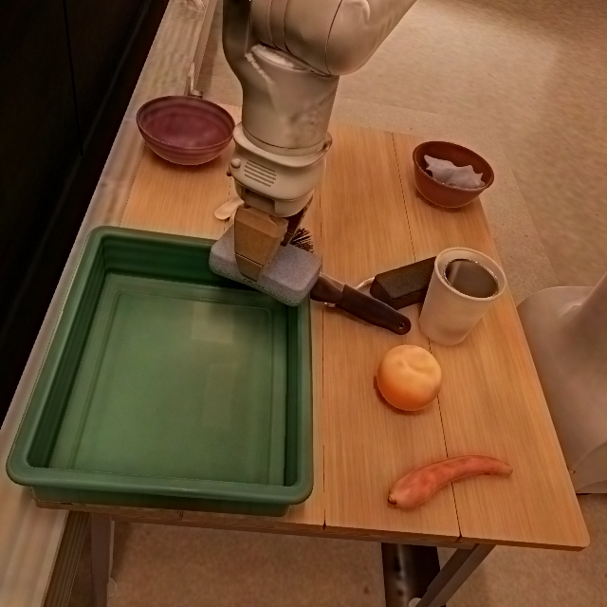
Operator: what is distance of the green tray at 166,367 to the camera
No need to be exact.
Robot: From the viewpoint of this photo, the green tray at 166,367 is 70 centimeters away.
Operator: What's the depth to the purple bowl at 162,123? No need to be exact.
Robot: The purple bowl at 162,123 is at a depth of 100 centimeters.
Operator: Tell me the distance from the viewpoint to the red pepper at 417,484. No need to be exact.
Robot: The depth of the red pepper at 417,484 is 62 centimeters.
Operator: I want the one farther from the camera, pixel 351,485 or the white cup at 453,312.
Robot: Comparing how far pixel 351,485 and the white cup at 453,312 are from the camera, the farther is the white cup at 453,312.
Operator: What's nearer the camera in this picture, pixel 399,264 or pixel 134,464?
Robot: Between pixel 399,264 and pixel 134,464, the one closer to the camera is pixel 134,464.
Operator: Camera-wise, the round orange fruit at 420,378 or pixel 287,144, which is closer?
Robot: The round orange fruit at 420,378 and pixel 287,144 differ in depth, and the closer of them is pixel 287,144.
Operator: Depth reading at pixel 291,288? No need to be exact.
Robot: From the viewpoint of this photo, pixel 291,288 is 63 centimeters away.
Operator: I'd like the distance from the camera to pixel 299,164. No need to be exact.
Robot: Relative to the camera, pixel 299,164 sits at a depth of 52 centimeters.
